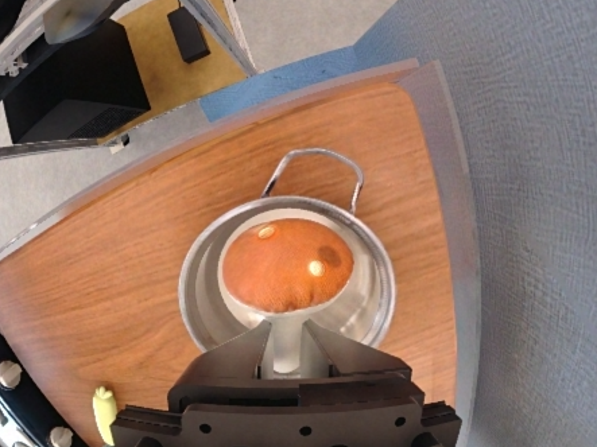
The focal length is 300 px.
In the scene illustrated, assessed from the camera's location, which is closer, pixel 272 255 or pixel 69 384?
pixel 272 255

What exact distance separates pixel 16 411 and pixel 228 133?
331 millimetres

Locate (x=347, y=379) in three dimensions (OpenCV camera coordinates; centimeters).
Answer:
(1.2, 3.7, 6.5)

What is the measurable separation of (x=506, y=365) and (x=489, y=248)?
0.114m

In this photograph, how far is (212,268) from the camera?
0.504 feet

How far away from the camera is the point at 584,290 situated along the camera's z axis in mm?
118

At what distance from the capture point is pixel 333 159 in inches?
5.55

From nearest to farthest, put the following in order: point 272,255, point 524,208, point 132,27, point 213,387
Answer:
point 213,387 < point 272,255 < point 524,208 < point 132,27

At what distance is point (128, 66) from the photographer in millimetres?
544

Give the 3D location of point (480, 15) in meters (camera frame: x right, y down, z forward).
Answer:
(0.110, -0.125, 0.128)

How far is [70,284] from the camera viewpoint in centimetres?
16.2

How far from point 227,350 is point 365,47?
30.9 cm

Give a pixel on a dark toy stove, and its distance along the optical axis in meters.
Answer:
[37,440], 0.166 meters

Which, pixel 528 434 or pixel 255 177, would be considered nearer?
pixel 255 177

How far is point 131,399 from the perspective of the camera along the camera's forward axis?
0.188 metres

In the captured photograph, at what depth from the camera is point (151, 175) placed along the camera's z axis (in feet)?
0.471

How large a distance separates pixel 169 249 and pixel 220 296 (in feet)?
0.127

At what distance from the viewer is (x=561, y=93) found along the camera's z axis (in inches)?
4.04
